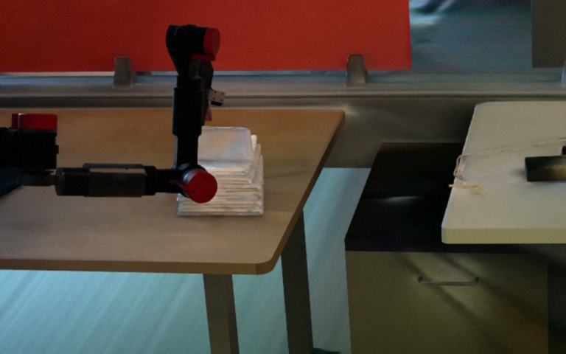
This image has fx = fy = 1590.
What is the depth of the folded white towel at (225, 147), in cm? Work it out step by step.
Physical size ≈ 7.7 cm
Endpoints: (225, 160), (227, 126)
Apparent size = √((227 - 225)² + (160 - 126)²) = 34 px
Depth = focal length · physical size / apparent size = 1590 · 7.7 / 34 = 360.1 cm
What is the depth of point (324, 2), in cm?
396.9
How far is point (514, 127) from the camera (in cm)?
374.6
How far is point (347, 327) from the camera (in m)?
4.492
